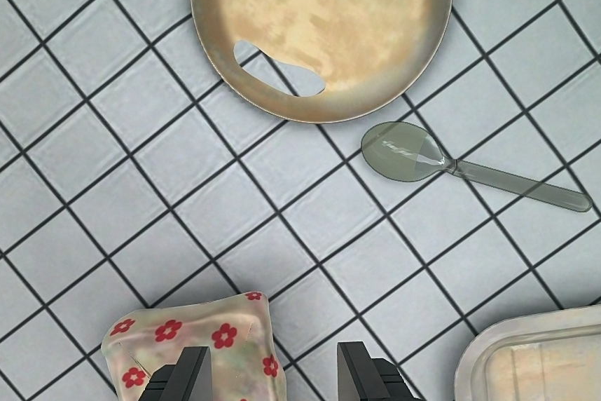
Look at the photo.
Query: Does the translucent spoon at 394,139 lie closer than 15 centimetres to the tips of the claw?
Options: No | Yes
Result: No
Query: Does the round metal plate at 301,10 lie closer than 30 centimetres to the tips of the claw?
Options: Yes | No
Result: Yes
Query: Does the surface at 347,8 lie closer than 12 centimetres to the tips of the claw?
Options: Yes | No
Result: No
